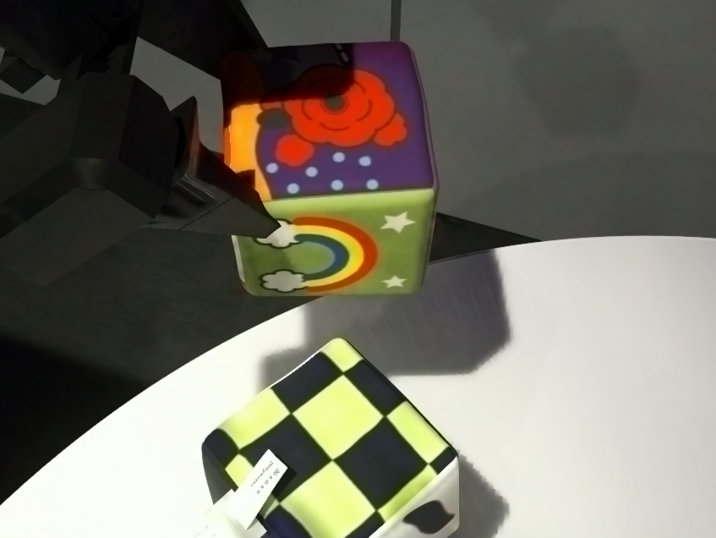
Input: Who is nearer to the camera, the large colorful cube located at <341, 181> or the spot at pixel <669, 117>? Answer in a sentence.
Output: Between the large colorful cube located at <341, 181> and the spot at pixel <669, 117>, the one that comes first in depth is the large colorful cube located at <341, 181>.
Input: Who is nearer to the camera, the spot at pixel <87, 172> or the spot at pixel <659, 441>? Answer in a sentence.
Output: Between the spot at pixel <87, 172> and the spot at pixel <659, 441>, the one that comes first in depth is the spot at pixel <87, 172>.
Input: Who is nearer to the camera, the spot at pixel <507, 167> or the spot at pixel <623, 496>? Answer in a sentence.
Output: Between the spot at pixel <507, 167> and the spot at pixel <623, 496>, the one that comes first in depth is the spot at pixel <623, 496>.
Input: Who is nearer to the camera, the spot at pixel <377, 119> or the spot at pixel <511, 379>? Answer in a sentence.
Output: Between the spot at pixel <377, 119> and the spot at pixel <511, 379>, the one that comes first in depth is the spot at pixel <377, 119>.
